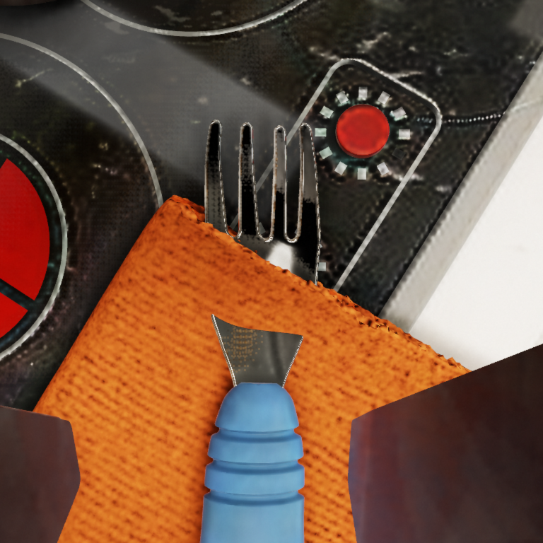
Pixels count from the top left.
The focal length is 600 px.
<question>how much distance between gripper fingers and the blue handled utensil located at 268,511</question>
<answer>About 35 mm</answer>
<question>Please estimate how far point 112,310 lies ahead of the gripper tips along its pointing axis.</question>
<answer>About 46 mm</answer>
<question>Sideways adjustment for point 112,310?</question>
<answer>Left by 26 mm</answer>
<question>Forward gap along the gripper's pointing direction between gripper tips and point 219,256?</question>
<answer>About 49 mm</answer>
